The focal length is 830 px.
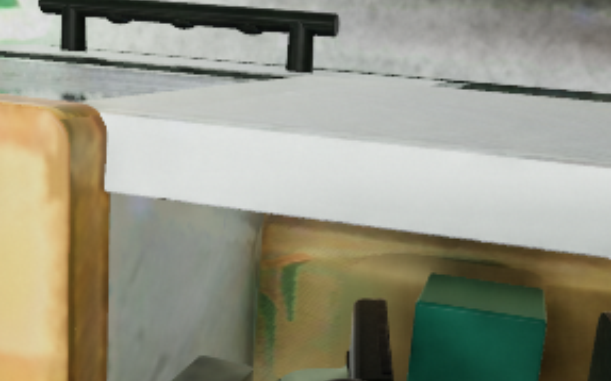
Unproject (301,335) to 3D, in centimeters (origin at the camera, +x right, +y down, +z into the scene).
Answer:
(-0.1, 3.6, 20.8)

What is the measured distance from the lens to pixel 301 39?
1.670 feet

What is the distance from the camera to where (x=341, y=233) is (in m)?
0.202

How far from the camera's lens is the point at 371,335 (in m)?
0.147

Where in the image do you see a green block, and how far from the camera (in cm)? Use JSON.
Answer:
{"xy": [482, 365], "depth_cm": 17.0}

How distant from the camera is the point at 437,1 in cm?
65.6

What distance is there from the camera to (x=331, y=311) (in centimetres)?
20.5

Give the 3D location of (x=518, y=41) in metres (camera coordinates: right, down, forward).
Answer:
(0.165, -0.115, 0.642)

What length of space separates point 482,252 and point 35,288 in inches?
4.25

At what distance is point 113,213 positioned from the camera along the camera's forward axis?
0.438 feet

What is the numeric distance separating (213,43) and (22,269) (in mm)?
610

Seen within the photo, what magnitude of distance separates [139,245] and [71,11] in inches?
17.58

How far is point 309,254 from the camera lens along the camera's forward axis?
20.5cm

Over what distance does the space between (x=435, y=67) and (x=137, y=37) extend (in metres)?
0.262

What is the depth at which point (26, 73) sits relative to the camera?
453 mm
